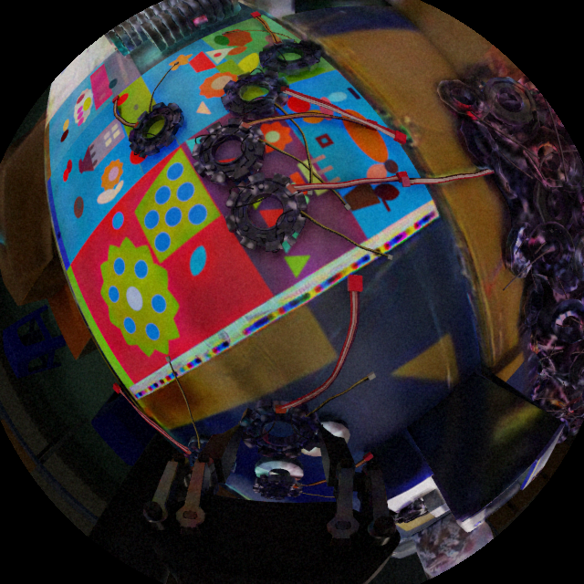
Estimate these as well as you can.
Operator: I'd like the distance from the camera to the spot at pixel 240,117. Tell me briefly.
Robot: Roughly 5.9 inches from the viewpoint.
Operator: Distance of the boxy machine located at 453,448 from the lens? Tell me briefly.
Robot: Roughly 5.3 inches.
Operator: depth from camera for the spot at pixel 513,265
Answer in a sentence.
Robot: Its depth is about 5.6 inches.
